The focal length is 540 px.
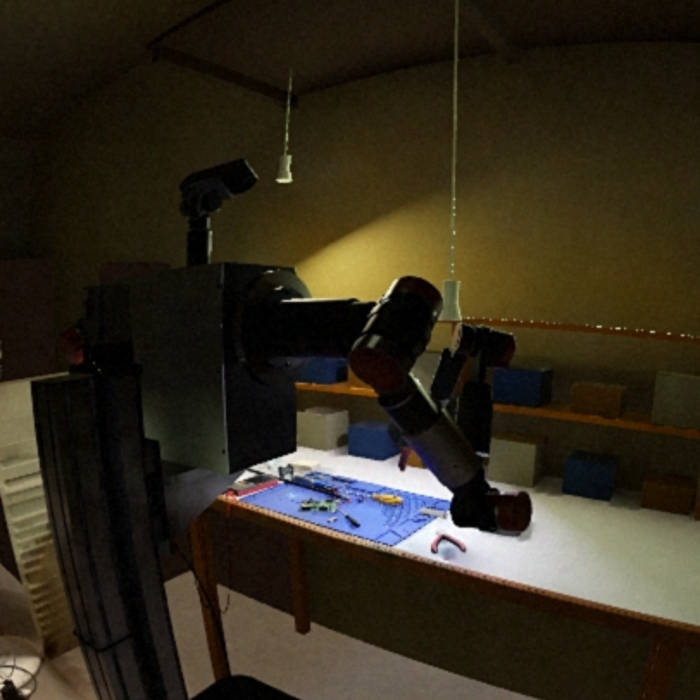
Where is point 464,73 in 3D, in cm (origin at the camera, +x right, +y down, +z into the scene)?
(33.3, -90.5, 156.6)

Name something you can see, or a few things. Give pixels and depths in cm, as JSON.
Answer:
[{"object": "blue silicone work mat", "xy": [281, 499], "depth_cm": 125.5}]

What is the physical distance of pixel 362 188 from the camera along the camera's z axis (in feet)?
5.917

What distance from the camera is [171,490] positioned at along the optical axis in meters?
0.753

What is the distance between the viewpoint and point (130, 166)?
265.3 centimetres

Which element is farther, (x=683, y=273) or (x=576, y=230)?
(x=576, y=230)

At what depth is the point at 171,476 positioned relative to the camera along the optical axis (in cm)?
73.9

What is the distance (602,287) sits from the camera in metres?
1.359

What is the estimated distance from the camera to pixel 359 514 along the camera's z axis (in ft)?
3.763

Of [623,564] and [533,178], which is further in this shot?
[533,178]

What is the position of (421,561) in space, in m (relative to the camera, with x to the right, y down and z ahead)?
(0.126, 0.377, 0.907)

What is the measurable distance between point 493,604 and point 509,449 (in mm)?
614

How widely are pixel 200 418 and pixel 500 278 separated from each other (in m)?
1.056

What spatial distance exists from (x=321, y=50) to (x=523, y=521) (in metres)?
1.521

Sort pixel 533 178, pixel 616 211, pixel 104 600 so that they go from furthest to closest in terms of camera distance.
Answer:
pixel 533 178
pixel 616 211
pixel 104 600

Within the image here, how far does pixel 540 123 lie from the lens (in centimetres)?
143.6

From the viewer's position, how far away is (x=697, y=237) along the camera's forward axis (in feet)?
3.930

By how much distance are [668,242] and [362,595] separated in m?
1.612
